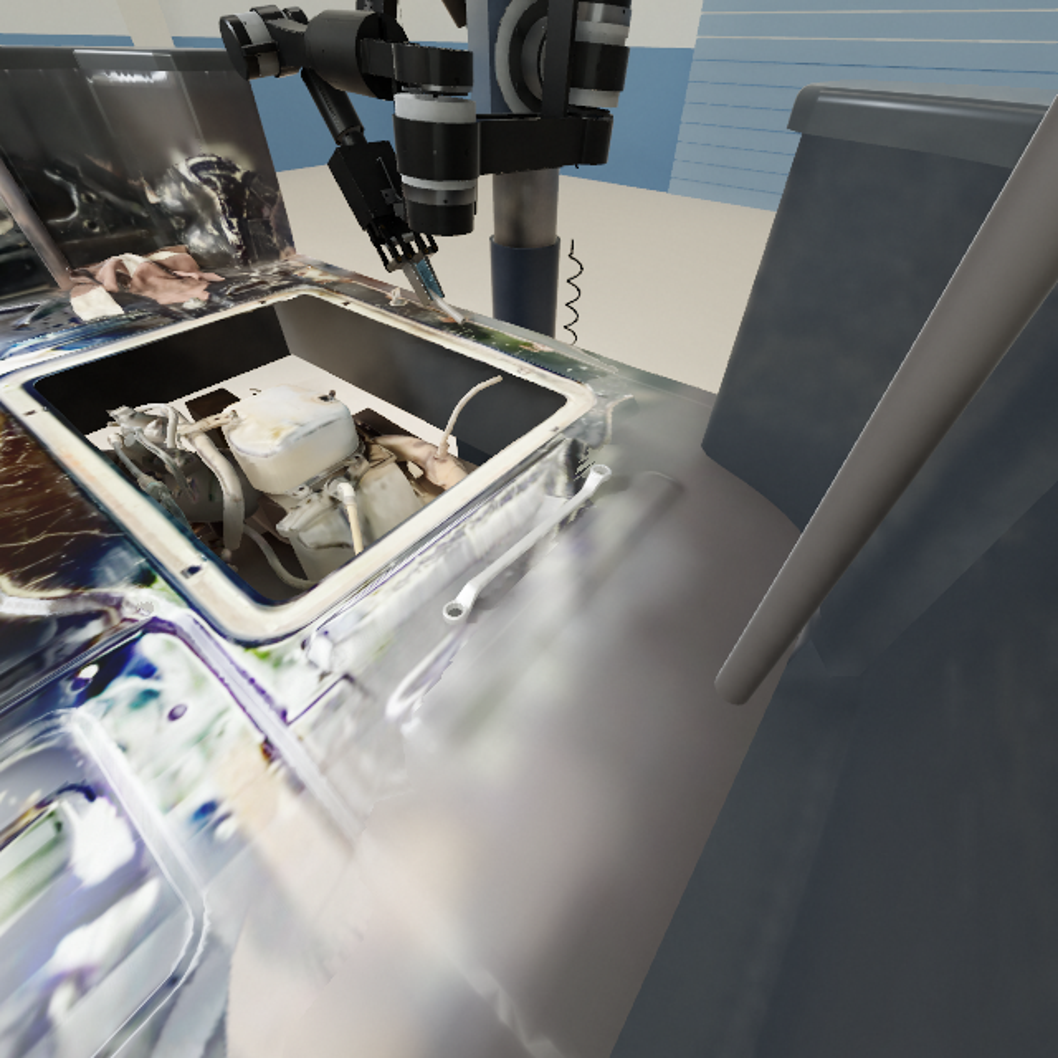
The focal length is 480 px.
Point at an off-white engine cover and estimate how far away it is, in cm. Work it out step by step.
Location: (301, 453)
Opposite edges: (239, 465), (350, 410)
Span in pixels = √((350 - 239)² + (465 - 410)²) = 124 px
Real span ≈ 16.6 cm
Depth = focal length × real span / span in pixels = 480 × 16.6 / 124 = 64.3 cm
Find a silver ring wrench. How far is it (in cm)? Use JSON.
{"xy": [478, 584], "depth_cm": 37.9}
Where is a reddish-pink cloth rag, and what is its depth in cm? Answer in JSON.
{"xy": [149, 283], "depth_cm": 86.1}
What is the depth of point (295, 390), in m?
0.731
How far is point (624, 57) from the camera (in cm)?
56.4
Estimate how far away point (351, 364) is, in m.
1.124
